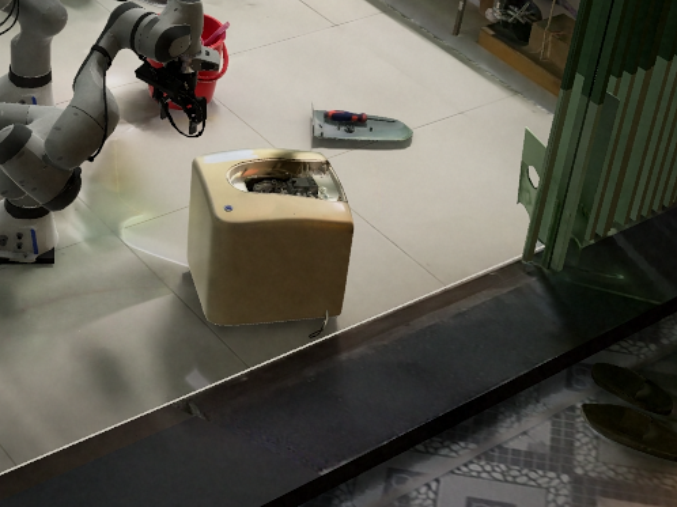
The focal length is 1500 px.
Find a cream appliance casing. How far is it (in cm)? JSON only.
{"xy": [260, 272], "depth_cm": 346.6}
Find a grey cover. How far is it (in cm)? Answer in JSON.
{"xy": [344, 131], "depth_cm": 433.4}
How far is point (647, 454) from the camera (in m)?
3.472
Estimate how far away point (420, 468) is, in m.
3.361
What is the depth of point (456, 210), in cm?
407.6
